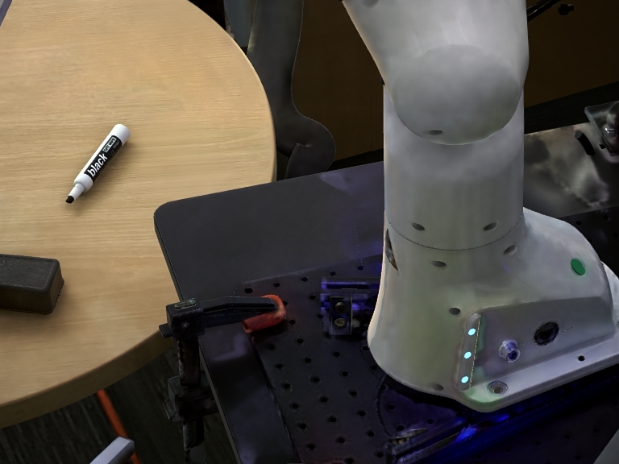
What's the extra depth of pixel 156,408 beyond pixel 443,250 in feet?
It's 4.1 ft deeper.
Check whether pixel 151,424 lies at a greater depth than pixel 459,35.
Yes.
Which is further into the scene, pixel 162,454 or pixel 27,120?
My answer is pixel 162,454.
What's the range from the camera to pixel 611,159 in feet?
8.6 ft or so.
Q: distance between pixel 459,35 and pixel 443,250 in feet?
About 0.8 ft.
